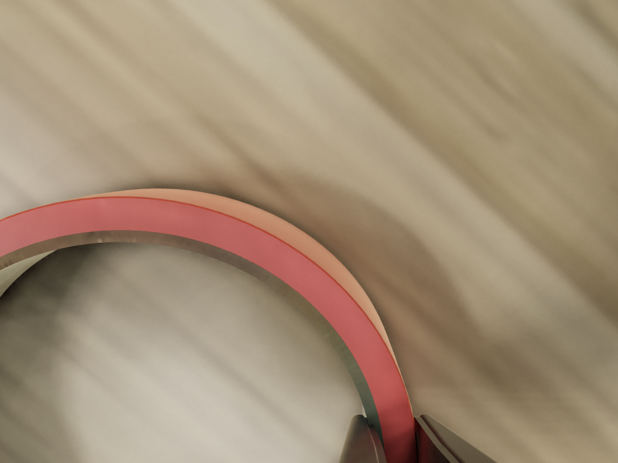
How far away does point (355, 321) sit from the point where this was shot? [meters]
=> 0.101 m.
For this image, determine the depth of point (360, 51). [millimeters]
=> 118 mm.
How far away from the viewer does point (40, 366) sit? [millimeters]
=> 130 mm.
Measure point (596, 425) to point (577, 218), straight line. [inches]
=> 1.6 in.
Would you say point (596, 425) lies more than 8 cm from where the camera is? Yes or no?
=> Yes.
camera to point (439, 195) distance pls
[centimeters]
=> 12.2 cm.
